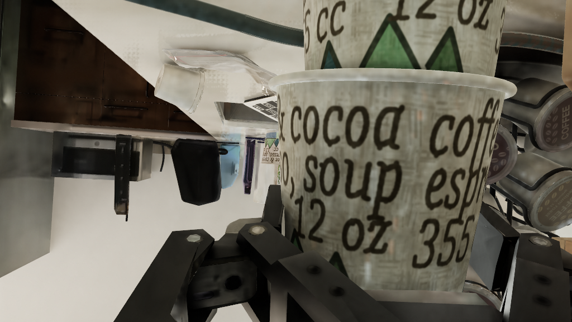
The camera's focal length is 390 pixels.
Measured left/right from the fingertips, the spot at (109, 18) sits 6.7 in left.
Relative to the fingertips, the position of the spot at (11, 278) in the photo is lower.
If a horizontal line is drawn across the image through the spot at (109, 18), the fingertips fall below it.
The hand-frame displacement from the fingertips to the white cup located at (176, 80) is 6.2 in left, 0.9 in up and 10.3 in forward.
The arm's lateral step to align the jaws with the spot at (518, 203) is 5.2 in right.
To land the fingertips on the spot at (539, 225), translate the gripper 5.8 in right, 2.3 in down and 3.8 in forward.
